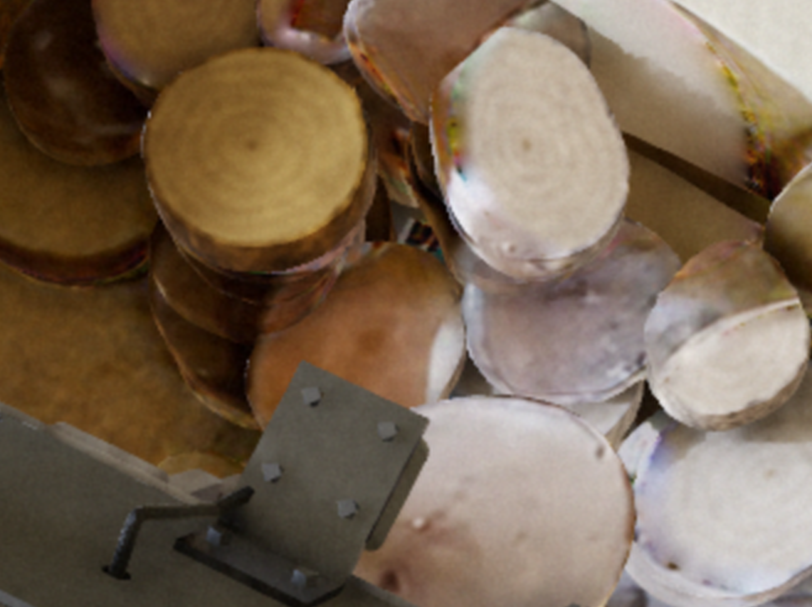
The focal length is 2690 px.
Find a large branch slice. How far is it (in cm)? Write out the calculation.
Pixel: (262, 159)
Edges: (224, 52), (293, 325)
Apparent size = sqrt((293 - 224)^2 + (325 - 52)^2) = 282 px
Real size ≈ 7.8 cm
Depth = focal length * real size / apparent size = 2690 * 7.8 / 282 = 74.4 cm
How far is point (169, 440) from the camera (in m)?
0.779
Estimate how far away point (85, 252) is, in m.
0.777
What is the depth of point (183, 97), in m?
0.740
